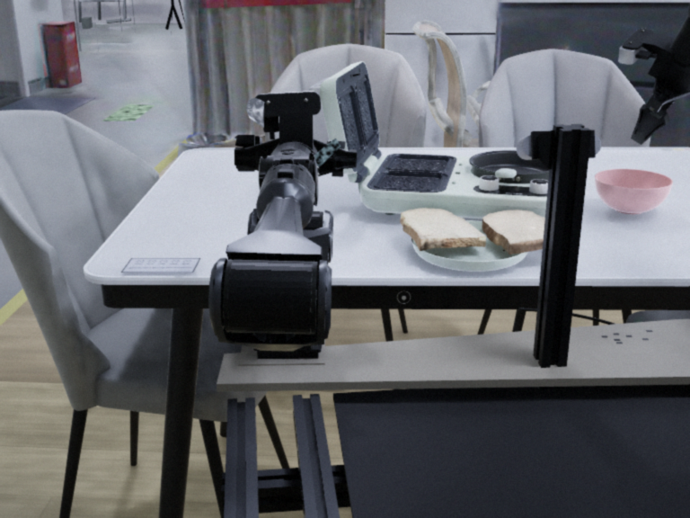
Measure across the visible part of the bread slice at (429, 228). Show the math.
Physical size: about 11.0 cm
Edges: (403, 230), (473, 226)
Size in pixels = sqrt((473 - 403)^2 + (230 - 226)^2) = 70 px
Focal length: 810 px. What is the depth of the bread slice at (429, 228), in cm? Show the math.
Distance from the camera = focal length * physical size / size in pixels = 810 * 11.0 / 70 = 127.3 cm
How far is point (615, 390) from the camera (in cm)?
93.9
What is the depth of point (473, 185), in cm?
140.3
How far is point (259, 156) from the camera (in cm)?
102.3
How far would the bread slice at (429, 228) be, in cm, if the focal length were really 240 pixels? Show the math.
Distance from the camera = focal length * physical size / size in pixels = 240 * 11.0 / 70 = 37.7 cm
